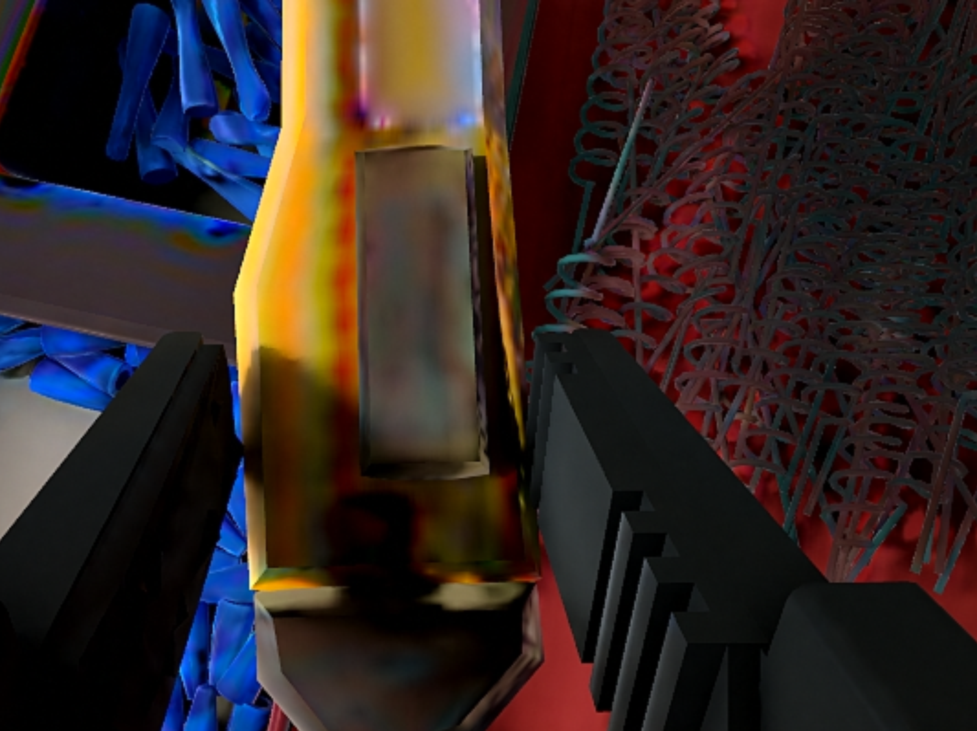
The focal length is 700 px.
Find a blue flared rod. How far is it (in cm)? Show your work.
Position in the image: (142, 43)
Endpoints: (122, 161), (153, 5)
Span in the image = sqrt((153 - 122)^2 + (161 - 5)^2) = 159 px
Real span: about 3.7 cm
Distance = focal length * real span / span in the image = 700 * 3.7 / 159 = 16.3 cm
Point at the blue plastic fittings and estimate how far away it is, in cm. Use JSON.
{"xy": [235, 185], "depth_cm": 16.8}
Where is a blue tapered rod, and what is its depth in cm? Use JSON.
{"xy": [252, 163], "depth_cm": 16.8}
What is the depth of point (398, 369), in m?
0.07
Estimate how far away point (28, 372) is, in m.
0.17
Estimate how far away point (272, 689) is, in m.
0.07
